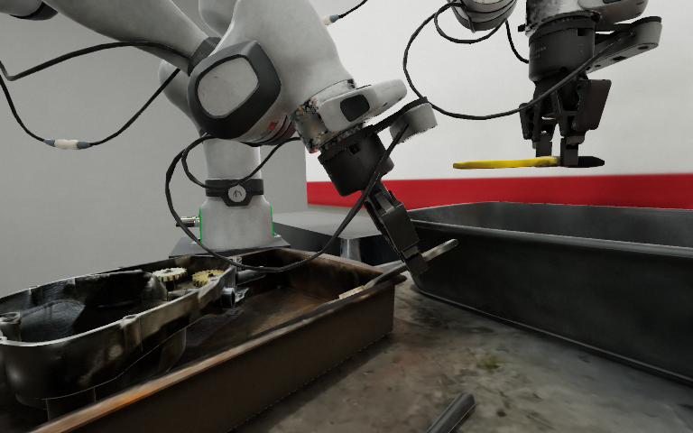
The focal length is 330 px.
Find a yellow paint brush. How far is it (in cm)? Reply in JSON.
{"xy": [533, 161], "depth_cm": 45.4}
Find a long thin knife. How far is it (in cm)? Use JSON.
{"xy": [466, 400], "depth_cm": 27.3}
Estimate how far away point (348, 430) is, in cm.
25.5
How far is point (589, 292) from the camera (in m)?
0.339
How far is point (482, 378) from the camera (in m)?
0.318
